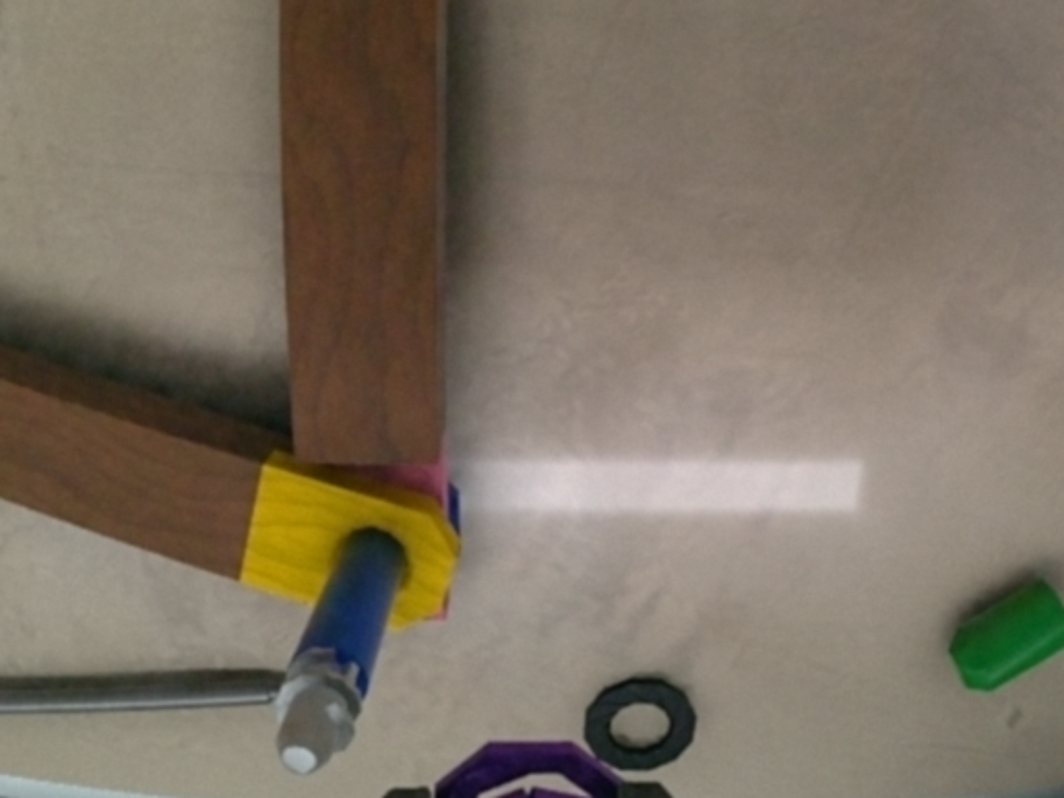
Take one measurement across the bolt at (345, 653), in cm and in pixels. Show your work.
Real span ≈ 1.2 cm
Opposite edges: (299, 639), (375, 662)
Span in pixels = sqrt((375 - 299)^2 + (662 - 639)^2) = 79 px
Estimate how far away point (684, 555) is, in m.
0.197
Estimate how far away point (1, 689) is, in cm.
21.6
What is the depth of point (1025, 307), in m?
0.177
